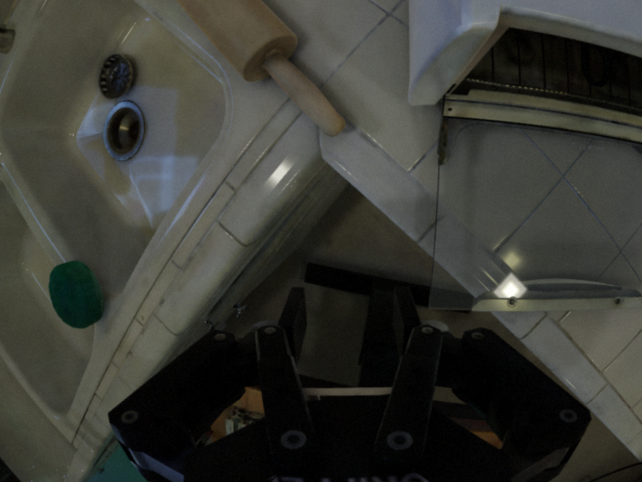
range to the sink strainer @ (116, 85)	22 in
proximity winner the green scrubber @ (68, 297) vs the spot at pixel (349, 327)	The green scrubber @ (68, 297)
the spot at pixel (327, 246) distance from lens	51 in
